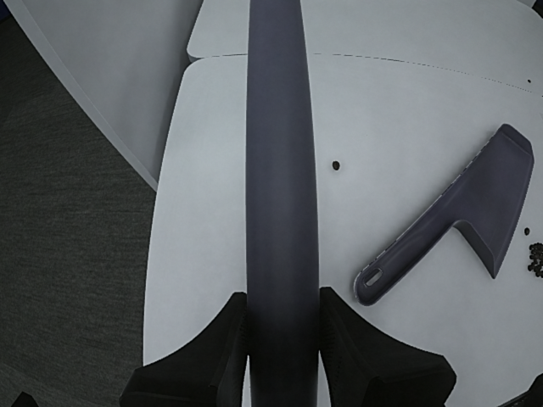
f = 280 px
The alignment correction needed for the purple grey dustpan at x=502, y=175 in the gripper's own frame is 30.0 centimetres to the right and 4.0 centimetres up.
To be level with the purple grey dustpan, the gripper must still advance 17.7 centimetres.
